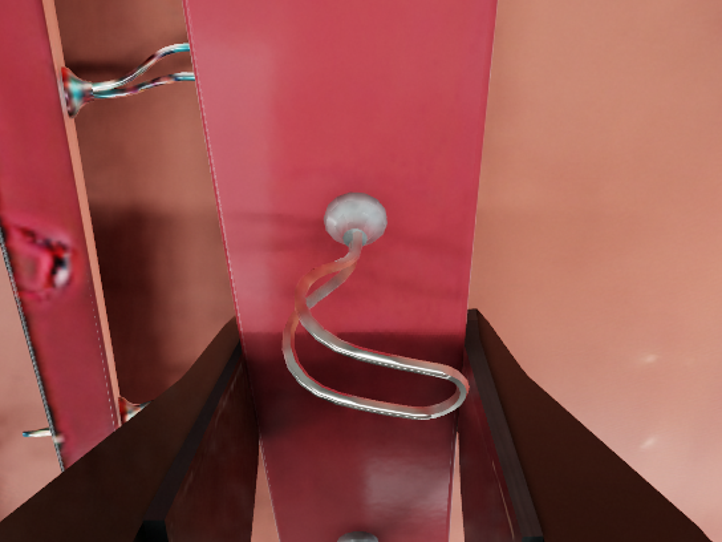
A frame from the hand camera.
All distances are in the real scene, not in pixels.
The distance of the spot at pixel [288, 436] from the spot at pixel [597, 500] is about 7.0 centimetres.
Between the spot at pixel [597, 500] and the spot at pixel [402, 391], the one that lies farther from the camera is the spot at pixel [402, 391].
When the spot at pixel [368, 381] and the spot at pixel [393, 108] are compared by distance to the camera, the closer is the spot at pixel [393, 108].
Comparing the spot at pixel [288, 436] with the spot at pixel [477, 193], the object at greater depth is the spot at pixel [288, 436].
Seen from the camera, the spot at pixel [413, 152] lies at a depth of 10.5 centimetres.
